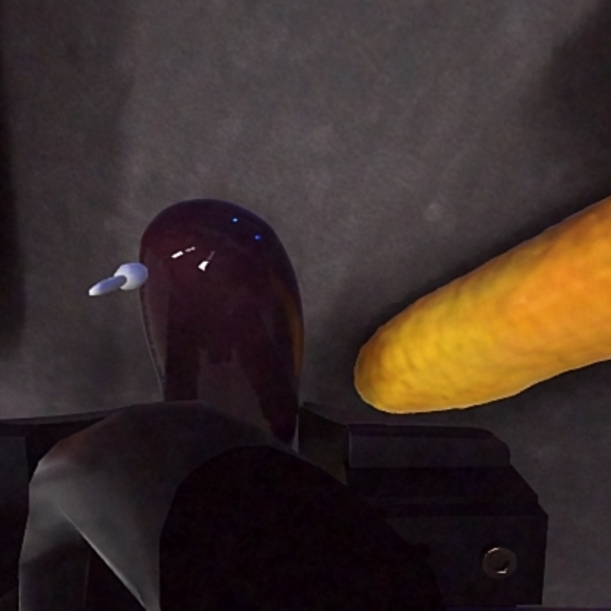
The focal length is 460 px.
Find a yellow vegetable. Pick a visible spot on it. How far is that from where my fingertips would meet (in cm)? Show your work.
Where the fingertips would meet: at (237, 410), depth ≈ 15.7 cm
Yellow vegetable: at (483, 323), depth ≈ 14.1 cm
Forward = object depth - fingertip depth = 14.1 - 15.7 = -1.6 cm
Right of the fingertips ≈ 7.7 cm
Down from the fingertips ≈ -3.0 cm
Total distance = √(forward² + right² + down²) = √((-1.6)² + 7.7² + (-3.0)²) = 8.4 cm
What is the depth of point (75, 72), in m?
0.18
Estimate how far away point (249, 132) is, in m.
0.17
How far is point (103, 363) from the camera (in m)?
0.26
